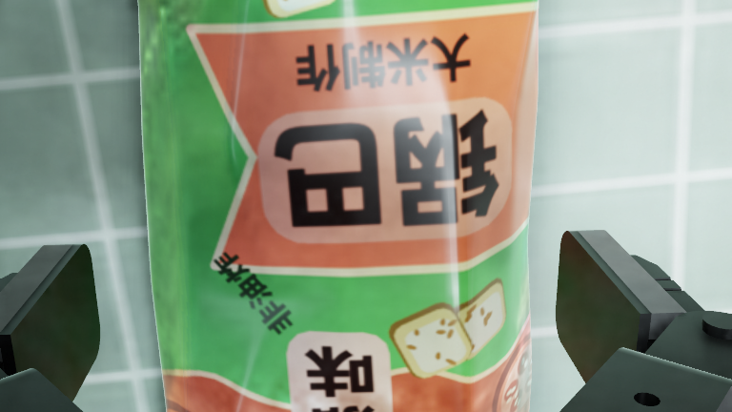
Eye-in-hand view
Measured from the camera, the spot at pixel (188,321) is 17 centimeters away.
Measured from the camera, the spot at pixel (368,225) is 16 centimeters away.
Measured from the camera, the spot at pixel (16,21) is 18 centimeters away.
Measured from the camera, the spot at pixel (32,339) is 11 centimeters away.
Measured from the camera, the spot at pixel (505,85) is 16 centimeters away.
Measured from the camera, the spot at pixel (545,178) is 20 centimeters away.
